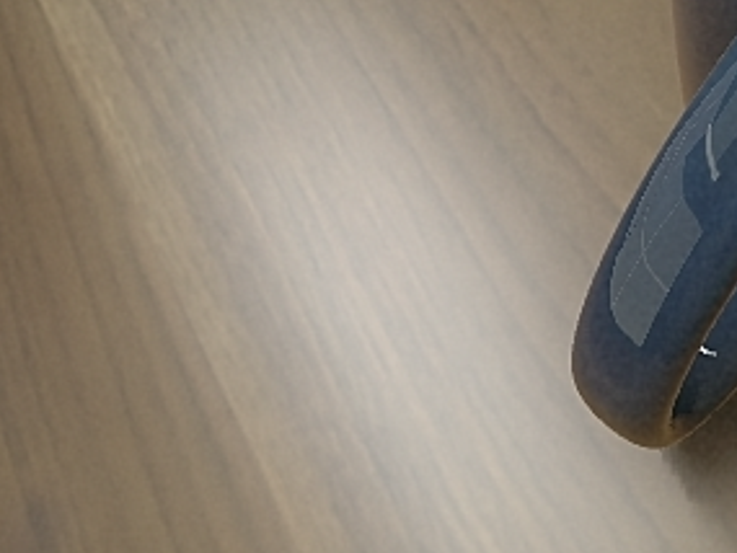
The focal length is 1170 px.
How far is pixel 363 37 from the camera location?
0.780 feet

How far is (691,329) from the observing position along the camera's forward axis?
0.136m

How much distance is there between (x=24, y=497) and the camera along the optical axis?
0.765 ft

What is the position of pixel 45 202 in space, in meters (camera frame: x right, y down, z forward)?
(-0.069, -0.016, 0.251)

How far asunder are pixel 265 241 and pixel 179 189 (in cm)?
2.3

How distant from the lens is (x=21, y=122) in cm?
25.9

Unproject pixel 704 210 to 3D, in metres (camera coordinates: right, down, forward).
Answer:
(0.037, -0.007, 0.128)

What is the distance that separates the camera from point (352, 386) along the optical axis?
0.217m

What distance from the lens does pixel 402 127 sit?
0.229 m

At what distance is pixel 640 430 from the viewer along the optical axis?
15.7 cm

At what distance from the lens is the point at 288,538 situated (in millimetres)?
213

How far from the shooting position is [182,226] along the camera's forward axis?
0.784ft

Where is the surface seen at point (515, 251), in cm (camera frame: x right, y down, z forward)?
(2.7, -0.4, 21.5)
